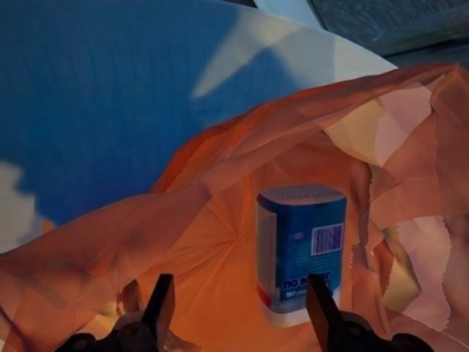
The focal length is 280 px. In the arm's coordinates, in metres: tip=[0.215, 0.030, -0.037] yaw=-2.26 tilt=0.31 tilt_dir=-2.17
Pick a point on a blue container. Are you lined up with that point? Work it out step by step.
Blue container: pixel (297, 249)
Going straight down, the gripper lands at: (220, 245)
Gap right in the picture ≈ 0.040 m
Gap up in the picture ≈ 0.011 m
Picture right, in the arm's axes = (cos(yaw), sin(yaw)) = (cos(-2.26), sin(-2.26)) = (-0.636, -0.772)
Picture up, in the arm's axes = (-sin(yaw), cos(yaw)) = (0.772, -0.636)
Move = gap right × picture right + gap up × picture up = 0.040 × (-0.636, -0.772) + 0.011 × (0.772, -0.636) = (-0.017, -0.038) m
Target = tip + move = (0.215, 0.030) + (-0.017, -0.038) = (0.198, -0.008) m
Length of the move = √((-0.017)² + (-0.038)²) = 0.042 m
Lined up (within 0.02 m)? 0.042 ≥ 0.02, so no
